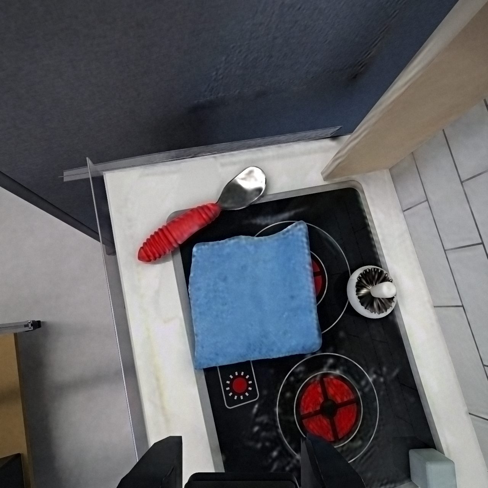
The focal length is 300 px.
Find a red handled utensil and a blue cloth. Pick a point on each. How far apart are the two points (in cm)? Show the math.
Red handled utensil: at (250, 178), depth ≈ 28.9 cm
Blue cloth: at (270, 294), depth ≈ 26.6 cm
Difference in the image plane ≈ 10.8 cm
Depth difference = 28.9 - 26.6 = 2.3 cm
Total distance = sqrt(difference in the image plane^2 + depth difference^2) = sqrt(10.8^2 + 2.3^2) = 11.0 cm
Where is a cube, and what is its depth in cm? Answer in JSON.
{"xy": [426, 461], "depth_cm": 24.2}
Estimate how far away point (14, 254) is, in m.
0.749
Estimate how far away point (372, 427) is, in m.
0.263
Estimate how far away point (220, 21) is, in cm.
28.6
